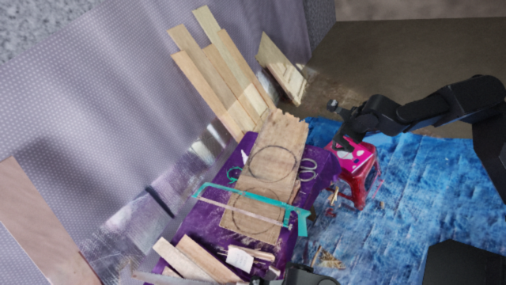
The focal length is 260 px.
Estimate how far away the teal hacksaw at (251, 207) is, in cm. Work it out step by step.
Real size ≈ 8.6 cm
Edge pixels: (249, 216), (256, 194)
Apparent size = sqrt((256 - 249)^2 + (216 - 194)^2) = 23 px
Depth = focal length * real size / apparent size = 260 * 8.6 / 23 = 97.2 cm
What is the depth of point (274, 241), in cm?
91.8
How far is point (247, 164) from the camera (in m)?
1.149
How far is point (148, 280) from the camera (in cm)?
96.1
